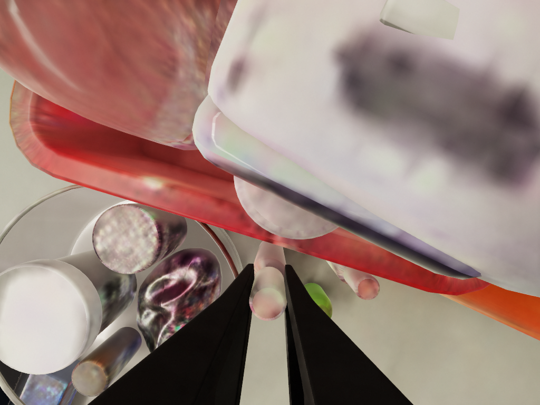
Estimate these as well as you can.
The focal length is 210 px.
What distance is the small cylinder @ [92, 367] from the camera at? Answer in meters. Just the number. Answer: 0.161
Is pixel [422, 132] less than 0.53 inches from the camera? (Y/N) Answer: N
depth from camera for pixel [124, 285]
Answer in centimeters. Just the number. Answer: 18.4
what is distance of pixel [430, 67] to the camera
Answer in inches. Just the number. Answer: 1.1
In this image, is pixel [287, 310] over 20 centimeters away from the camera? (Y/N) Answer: N
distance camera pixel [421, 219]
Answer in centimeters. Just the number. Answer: 3.3
